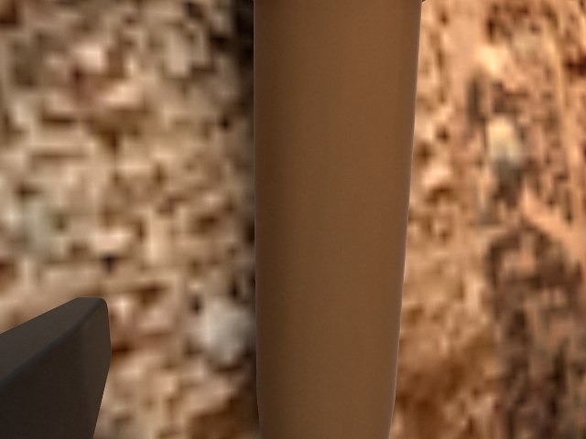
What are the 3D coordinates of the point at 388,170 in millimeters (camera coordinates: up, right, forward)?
(10, 19, 149)

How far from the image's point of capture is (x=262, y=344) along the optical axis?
6.15 inches

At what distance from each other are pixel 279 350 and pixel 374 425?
0.03 metres

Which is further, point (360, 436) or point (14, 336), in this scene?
point (360, 436)

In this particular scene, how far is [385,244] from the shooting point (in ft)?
0.49

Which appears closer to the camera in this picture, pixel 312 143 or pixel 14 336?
pixel 14 336

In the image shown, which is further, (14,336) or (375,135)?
(375,135)

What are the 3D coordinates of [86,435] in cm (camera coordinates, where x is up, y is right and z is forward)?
(-2.8, -2.7, 9.6)

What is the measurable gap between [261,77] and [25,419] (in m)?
0.09

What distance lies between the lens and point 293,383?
15.0 cm

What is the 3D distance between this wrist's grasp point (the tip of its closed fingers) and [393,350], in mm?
49

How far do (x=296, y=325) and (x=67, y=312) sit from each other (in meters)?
0.06

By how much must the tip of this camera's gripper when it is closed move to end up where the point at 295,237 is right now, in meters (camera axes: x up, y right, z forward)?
(0.013, -0.008, 0.039)

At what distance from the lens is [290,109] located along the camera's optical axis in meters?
0.15

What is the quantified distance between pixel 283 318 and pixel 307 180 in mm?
28

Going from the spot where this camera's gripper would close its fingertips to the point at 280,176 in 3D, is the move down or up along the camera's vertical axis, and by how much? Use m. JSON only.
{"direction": "up", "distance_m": 0.026}

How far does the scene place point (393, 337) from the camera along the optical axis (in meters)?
0.15

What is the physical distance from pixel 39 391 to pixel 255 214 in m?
0.08

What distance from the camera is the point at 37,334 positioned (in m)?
0.09

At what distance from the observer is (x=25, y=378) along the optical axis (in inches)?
3.08

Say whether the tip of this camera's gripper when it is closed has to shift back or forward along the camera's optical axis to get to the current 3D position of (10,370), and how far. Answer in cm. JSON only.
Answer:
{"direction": "back", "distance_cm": 3.2}

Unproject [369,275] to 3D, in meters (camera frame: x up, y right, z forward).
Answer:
(-0.011, 0.015, 0.148)

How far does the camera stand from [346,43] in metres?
0.14

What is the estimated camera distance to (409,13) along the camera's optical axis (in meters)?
0.15
